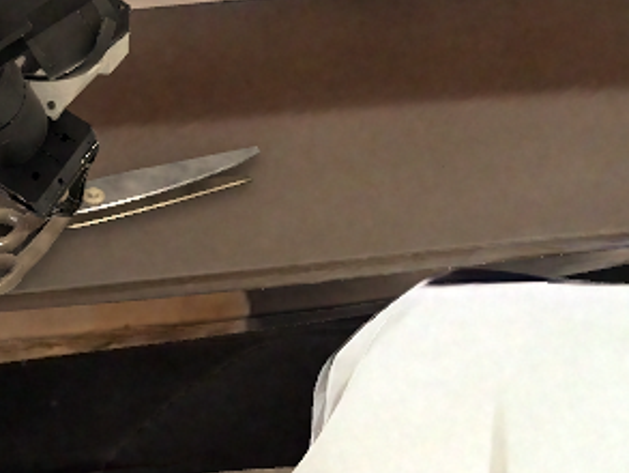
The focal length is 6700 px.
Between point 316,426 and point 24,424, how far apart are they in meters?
0.32

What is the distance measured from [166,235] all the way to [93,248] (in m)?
0.05

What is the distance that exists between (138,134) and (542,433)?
0.38 m

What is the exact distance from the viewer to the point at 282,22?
4.58 m

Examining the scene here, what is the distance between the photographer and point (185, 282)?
173.28 inches

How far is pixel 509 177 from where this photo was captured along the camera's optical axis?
176.31 inches

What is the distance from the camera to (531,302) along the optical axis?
4354 mm

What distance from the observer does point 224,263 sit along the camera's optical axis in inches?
173.50

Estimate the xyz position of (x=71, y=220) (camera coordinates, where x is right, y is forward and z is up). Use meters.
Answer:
(-0.160, 4.421, 0.011)

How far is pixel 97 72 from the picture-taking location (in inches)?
169.96

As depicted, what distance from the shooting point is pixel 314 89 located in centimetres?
453.1

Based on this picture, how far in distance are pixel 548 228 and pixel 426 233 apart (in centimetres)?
8.2

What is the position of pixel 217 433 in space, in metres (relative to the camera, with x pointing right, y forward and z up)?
(-0.067, 4.678, -0.137)

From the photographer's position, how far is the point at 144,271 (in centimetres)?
439.7
